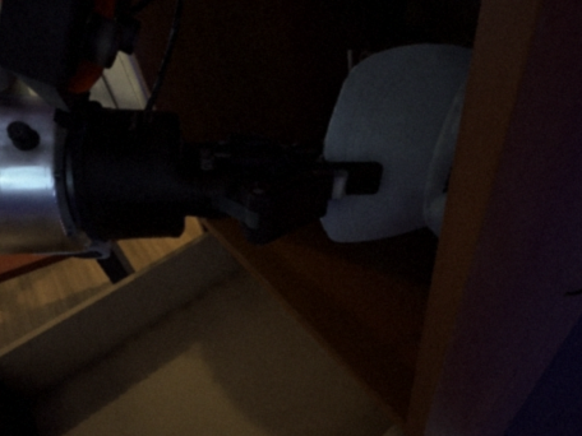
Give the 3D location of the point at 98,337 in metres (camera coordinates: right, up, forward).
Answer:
(-0.243, -0.151, 0.484)

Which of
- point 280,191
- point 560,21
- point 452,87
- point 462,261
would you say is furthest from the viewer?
point 452,87

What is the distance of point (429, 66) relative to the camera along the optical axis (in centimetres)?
26.0

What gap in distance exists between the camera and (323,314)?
362 millimetres

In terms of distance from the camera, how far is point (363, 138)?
0.250m

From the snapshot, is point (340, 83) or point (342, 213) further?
point (340, 83)

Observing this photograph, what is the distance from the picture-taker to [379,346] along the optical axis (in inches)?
13.02

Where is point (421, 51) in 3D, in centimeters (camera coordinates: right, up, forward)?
(8.7, 11.0, 26.0)

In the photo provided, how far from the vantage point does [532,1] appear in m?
0.089

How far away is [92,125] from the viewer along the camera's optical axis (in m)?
0.196

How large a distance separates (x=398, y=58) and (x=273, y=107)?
26.4 cm

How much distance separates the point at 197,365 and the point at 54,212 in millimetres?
342

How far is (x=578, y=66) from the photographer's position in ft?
0.388

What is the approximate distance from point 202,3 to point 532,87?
366mm

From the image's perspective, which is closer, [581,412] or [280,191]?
[280,191]

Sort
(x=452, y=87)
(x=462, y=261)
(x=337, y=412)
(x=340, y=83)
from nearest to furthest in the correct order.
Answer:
(x=462, y=261) < (x=452, y=87) < (x=337, y=412) < (x=340, y=83)

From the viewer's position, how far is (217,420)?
42.0 centimetres

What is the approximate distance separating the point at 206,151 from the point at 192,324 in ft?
1.115

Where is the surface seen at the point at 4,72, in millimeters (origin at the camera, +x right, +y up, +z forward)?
(-182, 93, 247)

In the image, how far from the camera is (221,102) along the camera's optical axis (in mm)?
451

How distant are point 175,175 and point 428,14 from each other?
49.1cm

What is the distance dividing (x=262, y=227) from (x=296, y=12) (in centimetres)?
36.1
